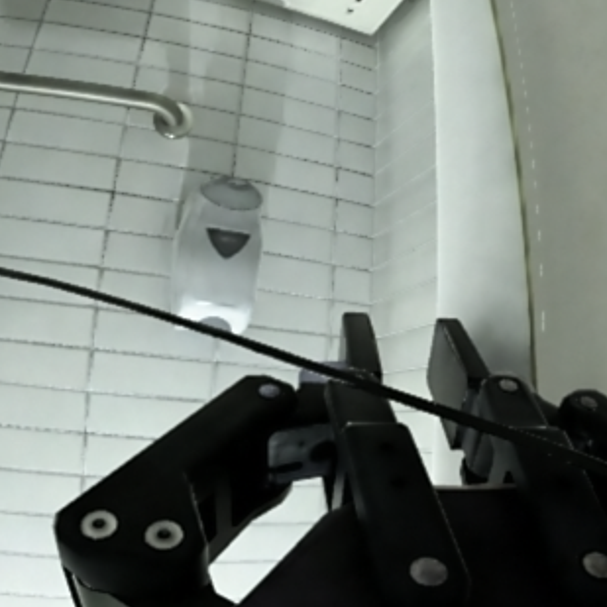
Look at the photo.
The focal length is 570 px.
Assess if the surface at (291, 230) is at a larger distance from the camera than the surface at (65, 197). (yes/no)
Answer:
yes
what's the real distance the surface at (454, 136) to the surface at (405, 114)
Answer:
1034mm
From the camera, how far is the surface at (4, 342)?
Answer:
900mm
Where along the depth axis is the surface at (454, 136), counting from the camera?
Answer:
192mm
Tell me the distance from the viewpoint to the surface at (244, 91).
Answer:
1174mm
Which sits further from the lens, the surface at (405, 114) or the surface at (97, 401)?
Answer:
the surface at (405, 114)
